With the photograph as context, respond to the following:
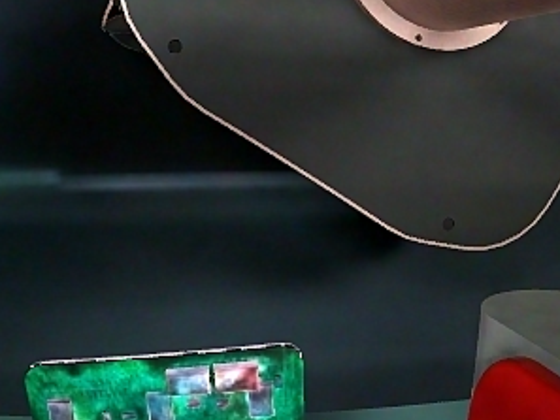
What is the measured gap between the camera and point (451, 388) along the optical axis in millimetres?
926

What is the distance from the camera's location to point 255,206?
0.827 meters

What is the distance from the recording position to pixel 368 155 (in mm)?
574

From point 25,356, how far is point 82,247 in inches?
7.35

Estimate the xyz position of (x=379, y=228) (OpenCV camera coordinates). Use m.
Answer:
(0.139, 0.025, 0.859)

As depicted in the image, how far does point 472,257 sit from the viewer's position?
888mm

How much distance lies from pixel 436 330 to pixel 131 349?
44.6 cm

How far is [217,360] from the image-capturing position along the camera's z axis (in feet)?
0.307

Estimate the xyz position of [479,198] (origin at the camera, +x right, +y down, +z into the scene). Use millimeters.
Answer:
(198, -12, 599)

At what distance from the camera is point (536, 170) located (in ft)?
1.978

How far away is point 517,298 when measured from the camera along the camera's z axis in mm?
74

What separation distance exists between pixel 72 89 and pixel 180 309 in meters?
0.330

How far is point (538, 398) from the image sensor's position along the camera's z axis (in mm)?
53

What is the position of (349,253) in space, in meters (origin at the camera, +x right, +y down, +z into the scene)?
(0.097, 0.059, 0.859)

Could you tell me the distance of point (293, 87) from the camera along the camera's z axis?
1.812ft
